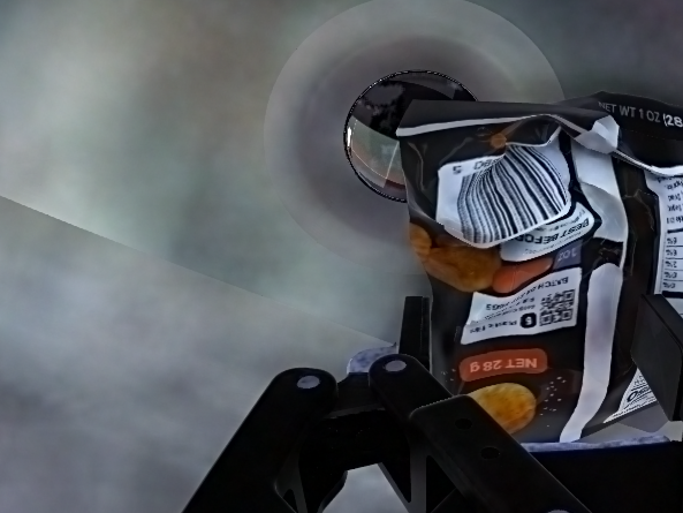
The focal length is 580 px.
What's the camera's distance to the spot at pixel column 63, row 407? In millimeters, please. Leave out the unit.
179
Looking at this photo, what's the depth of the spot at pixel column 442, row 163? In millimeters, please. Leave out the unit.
119
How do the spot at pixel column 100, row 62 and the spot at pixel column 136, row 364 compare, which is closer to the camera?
spot at pixel column 100, row 62
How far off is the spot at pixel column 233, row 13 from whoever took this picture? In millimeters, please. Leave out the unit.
150
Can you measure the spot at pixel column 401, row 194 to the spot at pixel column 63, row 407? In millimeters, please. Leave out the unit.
135
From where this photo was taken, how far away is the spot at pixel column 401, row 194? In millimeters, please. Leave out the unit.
185
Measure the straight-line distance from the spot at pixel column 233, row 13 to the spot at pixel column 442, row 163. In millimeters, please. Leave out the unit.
77
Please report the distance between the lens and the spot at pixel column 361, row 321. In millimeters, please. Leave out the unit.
205
